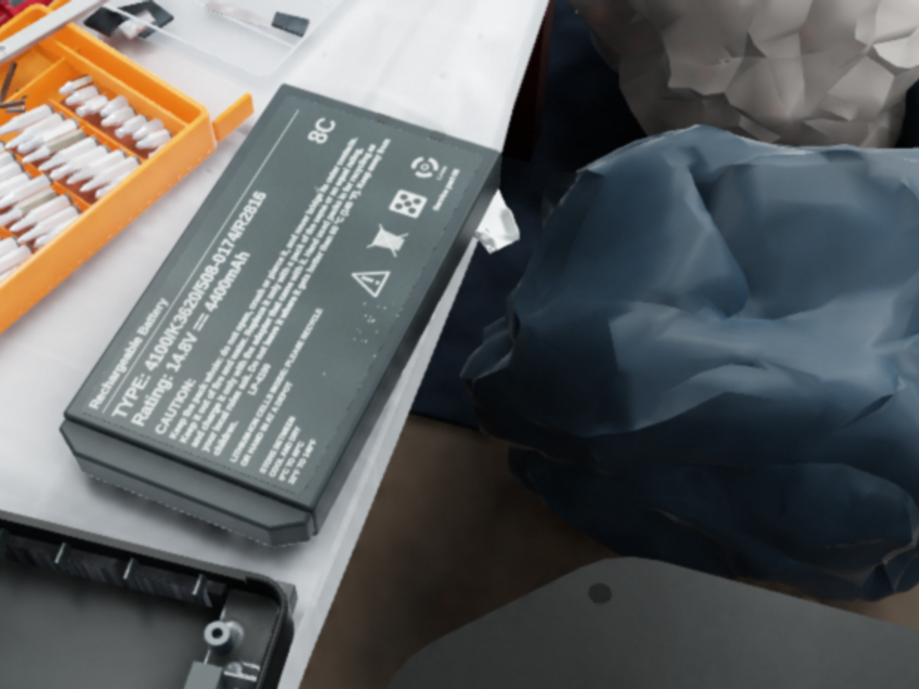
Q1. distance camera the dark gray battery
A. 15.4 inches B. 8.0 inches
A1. A

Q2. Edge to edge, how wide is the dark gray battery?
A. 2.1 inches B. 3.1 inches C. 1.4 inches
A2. B

